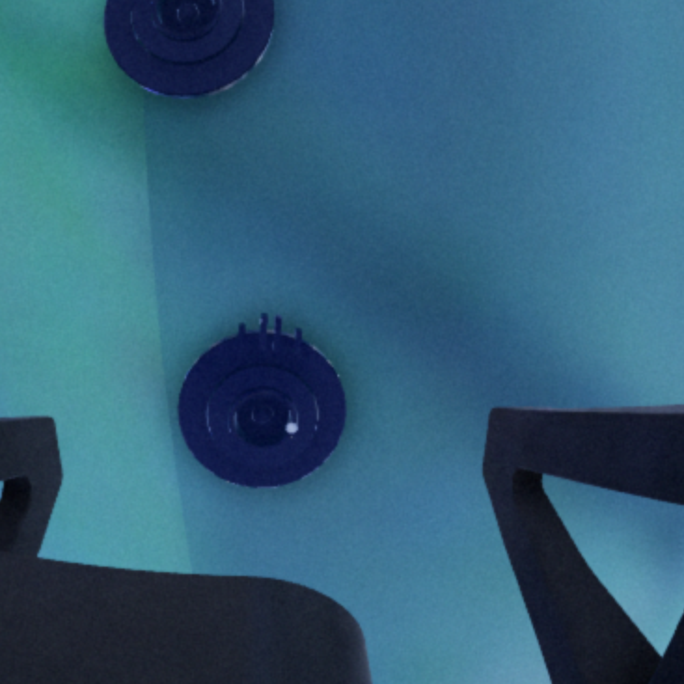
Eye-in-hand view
Find the distance between the dark disc near <205, 17> and the camera. A rough figure will do. Tell me briefly.
15 cm, roughly.
Looking at this photo, would you say the surface at <595, 416> is nearer to the camera than the surface at <297, 578>?
Yes
What depth does the camera see the surface at <561, 274> at? A rough figure will do. Answer in a sentence.
It's 20 cm away.
what depth is the surface at <259, 427> at
A rough figure will do. Tell me briefly.
Looks like 18 cm.
Depth reading at the surface at <560, 390>? A rough figure will do. Tell me briefly.
Depth: 21 cm.
Compute the depth of the surface at <356, 300> in camera coordinates. A rough figure will do. Tell me briefly.
Maybe 19 cm.
How far does the camera sit from the surface at <284, 563>? A rough figure will do. Tell me briefly.
Somewhere near 21 cm.
Work out how far the dark disc near <205, 17> is from the surface at <356, 300>. A rough figure will do. Tell me briefly.
Roughly 10 cm in a straight line.
